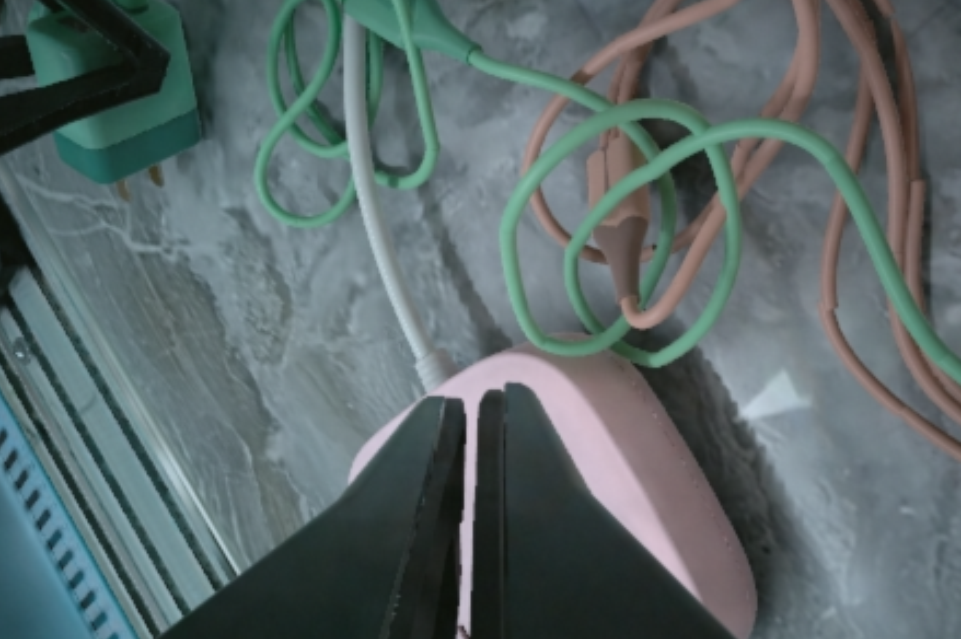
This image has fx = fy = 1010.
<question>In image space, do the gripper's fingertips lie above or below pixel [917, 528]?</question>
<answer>In the photo, the gripper's fingertips are above pixel [917, 528].</answer>
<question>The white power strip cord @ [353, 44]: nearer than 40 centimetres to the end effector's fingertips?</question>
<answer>Yep</answer>
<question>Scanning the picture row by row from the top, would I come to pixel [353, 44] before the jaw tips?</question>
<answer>Yep.</answer>
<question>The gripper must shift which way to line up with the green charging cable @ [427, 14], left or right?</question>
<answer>Left for the green charging cable @ [427, 14].</answer>
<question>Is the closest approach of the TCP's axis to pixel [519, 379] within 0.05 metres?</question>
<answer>Nope</answer>
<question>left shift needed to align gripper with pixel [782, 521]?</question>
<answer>Nope</answer>
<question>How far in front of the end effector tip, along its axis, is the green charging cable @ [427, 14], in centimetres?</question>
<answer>15.2 centimetres along the approach axis.</answer>
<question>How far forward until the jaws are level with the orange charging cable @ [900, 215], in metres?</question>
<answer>Approximately 0.095 metres.</answer>
